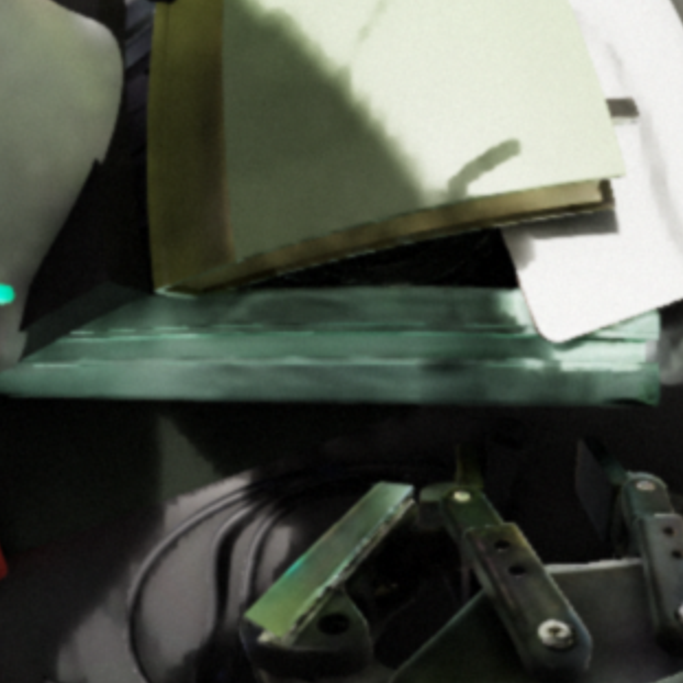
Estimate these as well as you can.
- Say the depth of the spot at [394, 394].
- 15.3 centimeters or so.
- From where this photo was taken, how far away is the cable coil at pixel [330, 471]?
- Close to 19.4 centimeters.
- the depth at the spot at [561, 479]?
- 18.7 centimeters, roughly.
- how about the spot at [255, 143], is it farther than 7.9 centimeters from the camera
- Yes.
